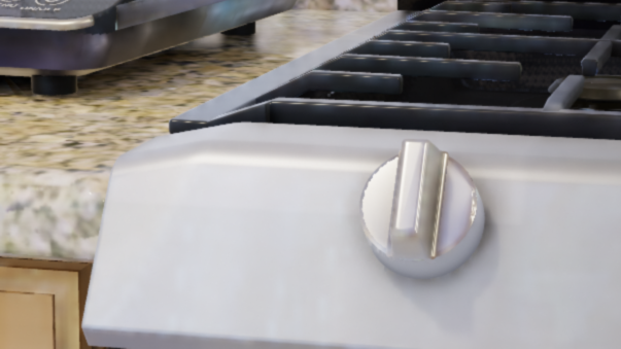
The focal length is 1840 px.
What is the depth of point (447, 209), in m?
0.675
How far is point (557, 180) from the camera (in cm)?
68.9
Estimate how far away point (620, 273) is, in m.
0.673
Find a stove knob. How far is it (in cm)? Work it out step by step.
Location: (410, 220)
Edges: (374, 171), (468, 258)
Apparent span = sqrt((468 - 374)^2 + (258 - 171)^2) = 128 px
Actual span: about 4.7 cm
Depth = focal length * actual span / apparent span = 1840 * 4.7 / 128 = 67.6 cm
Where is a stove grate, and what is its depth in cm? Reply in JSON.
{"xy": [357, 51], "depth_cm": 95.1}
